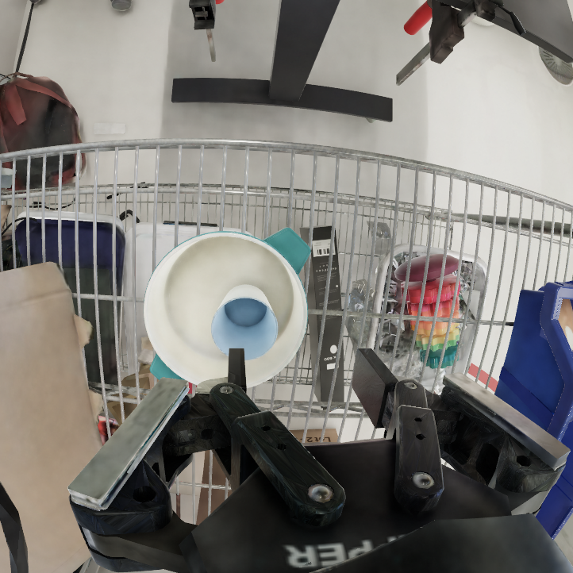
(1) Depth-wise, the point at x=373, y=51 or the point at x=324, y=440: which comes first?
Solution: the point at x=373, y=51
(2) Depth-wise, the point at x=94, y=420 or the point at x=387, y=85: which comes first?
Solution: the point at x=94, y=420
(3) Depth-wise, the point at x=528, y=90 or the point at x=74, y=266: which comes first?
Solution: the point at x=74, y=266
